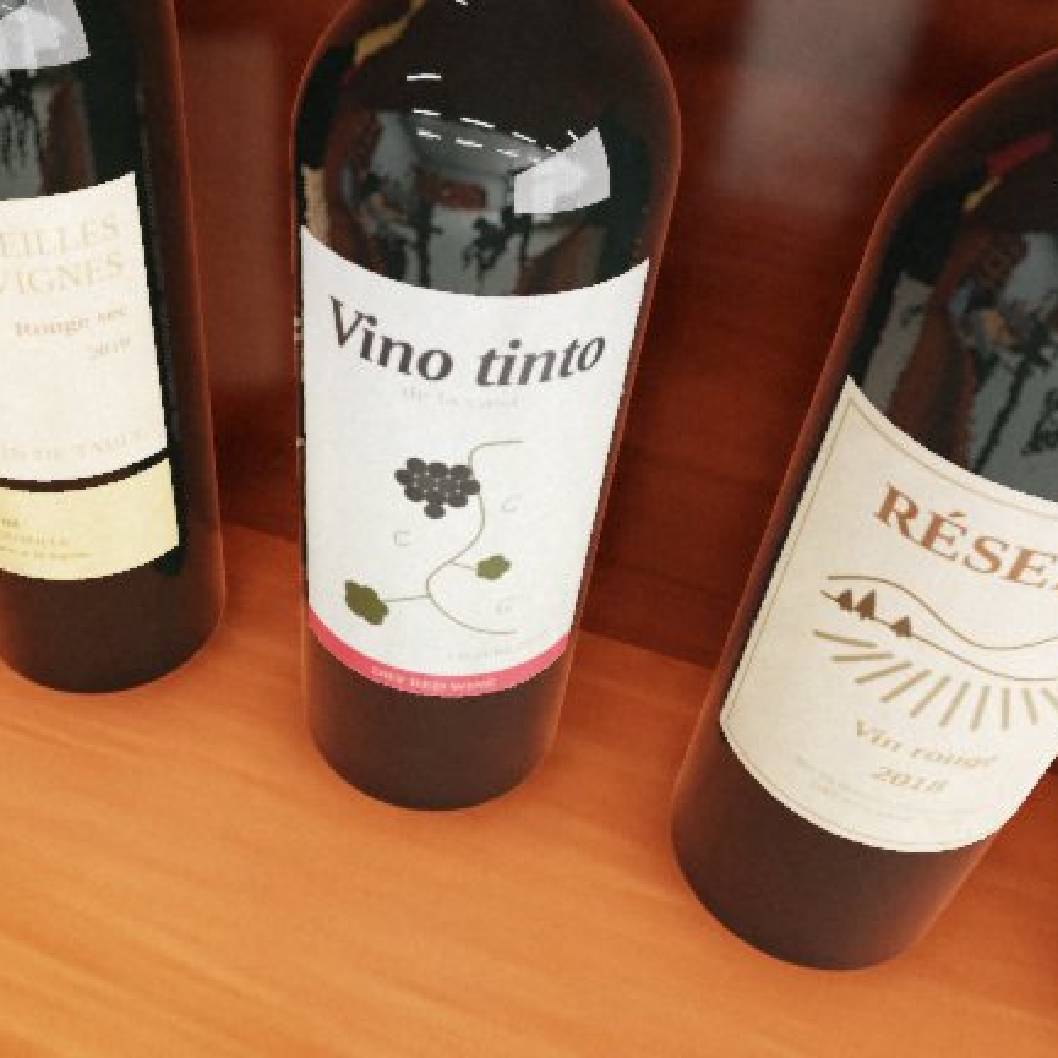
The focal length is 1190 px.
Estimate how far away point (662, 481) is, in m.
0.331
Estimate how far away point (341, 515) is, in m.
0.261
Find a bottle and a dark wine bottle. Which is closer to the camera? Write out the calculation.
Bottle: at (424, 525), depth ~ 25.0 cm
Dark wine bottle: at (922, 527), depth ~ 20.5 cm
Depths: 20.5 < 25.0
Closer: dark wine bottle
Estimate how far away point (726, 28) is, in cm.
24.7
